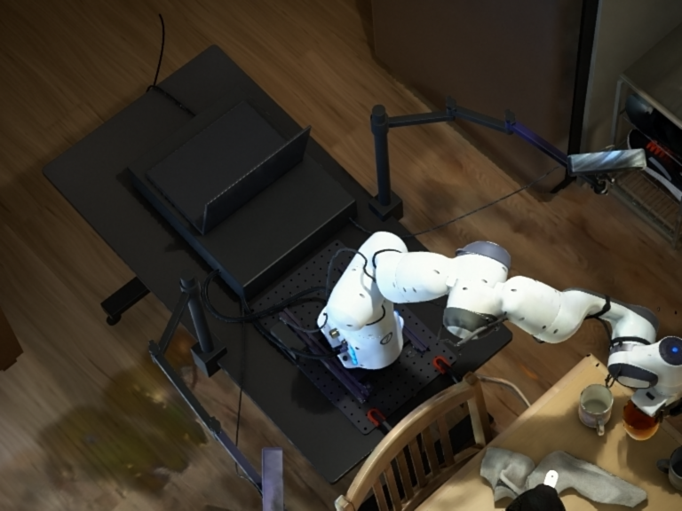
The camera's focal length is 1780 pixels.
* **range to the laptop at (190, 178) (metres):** 4.55
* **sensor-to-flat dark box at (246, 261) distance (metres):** 4.44
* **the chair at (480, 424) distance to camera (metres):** 4.39
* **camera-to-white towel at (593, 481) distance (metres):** 4.20
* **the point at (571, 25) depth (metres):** 4.61
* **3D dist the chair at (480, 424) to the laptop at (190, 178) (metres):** 0.97
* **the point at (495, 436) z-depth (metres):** 5.12
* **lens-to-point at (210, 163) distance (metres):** 4.56
